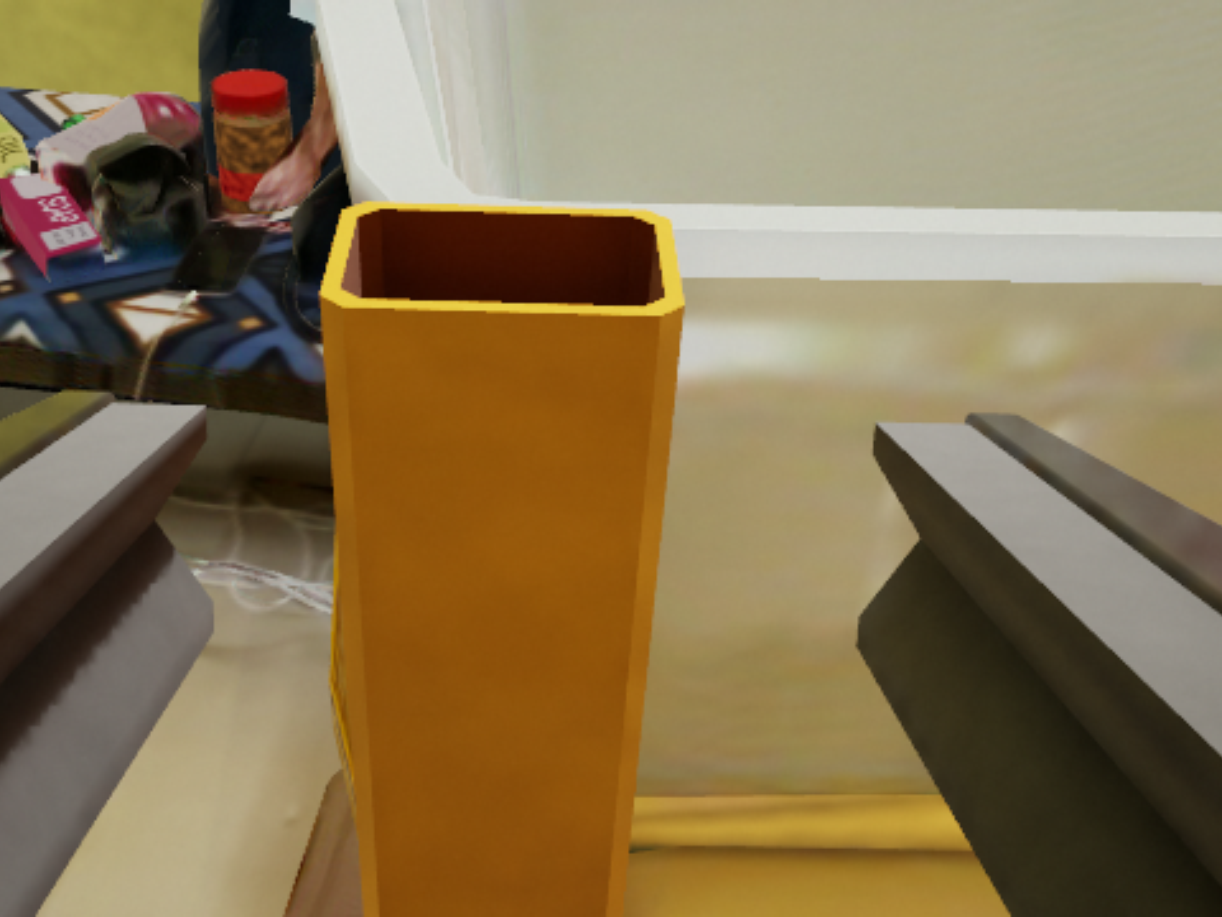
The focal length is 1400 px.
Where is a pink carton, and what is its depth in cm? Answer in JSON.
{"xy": [29, 202], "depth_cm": 158.0}
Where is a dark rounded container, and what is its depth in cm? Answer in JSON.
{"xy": [171, 205], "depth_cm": 157.2}
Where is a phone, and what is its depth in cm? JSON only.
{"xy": [232, 258], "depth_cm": 157.6}
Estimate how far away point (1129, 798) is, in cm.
7.3
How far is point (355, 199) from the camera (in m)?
0.168
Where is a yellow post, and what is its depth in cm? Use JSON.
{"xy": [566, 314], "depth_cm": 12.8}
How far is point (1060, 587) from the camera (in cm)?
7.4
